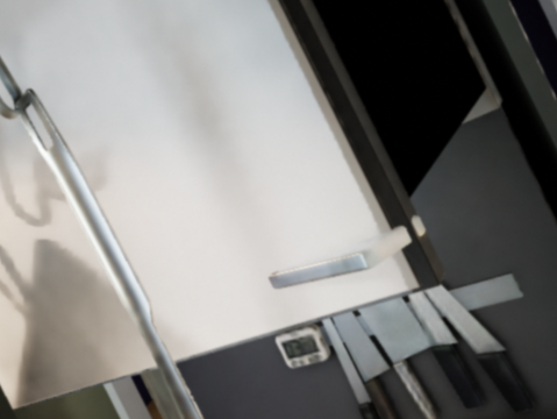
**Need depth of the kitchen knife at [445, 348] from the camera. (in centimetres)**
Its depth is about 98.5 cm.

**What distance separates the kitchen timer at [305, 348] from the cleaver at [404, 328] in centimetres?**
Just about 17.0 cm.

**Need the farther of the kitchen timer at [305, 348] and the hanging utensil at [133, 302] from the camera.**
That would be the kitchen timer.

**Looking at this photo, what's the depth of the cleaver at [404, 328] in centimetres?**
That's 100.8 cm.

